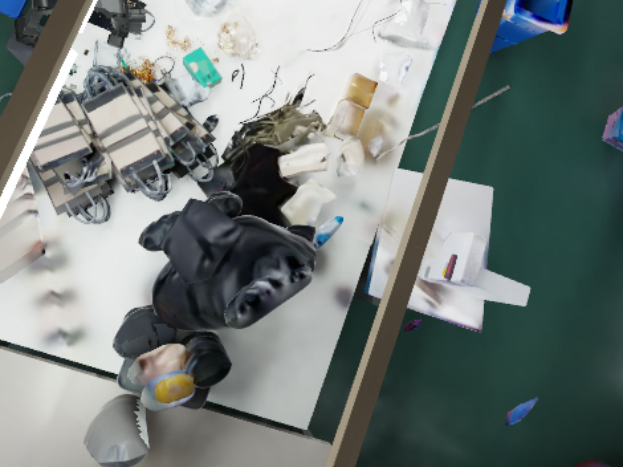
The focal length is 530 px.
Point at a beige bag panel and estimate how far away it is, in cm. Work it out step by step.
Location: (122, 122)
Endpoints: (103, 146), (146, 122)
Apparent size = √((146 - 103)² + (146 - 122)²) = 49 px
Real size ≈ 19.2 cm
Distance from the camera = focal length × real size / apparent size = 530 × 19.2 / 49 = 207.7 cm
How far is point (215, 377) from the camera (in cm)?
190.6
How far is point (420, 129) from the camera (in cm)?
340.3
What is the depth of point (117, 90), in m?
2.107
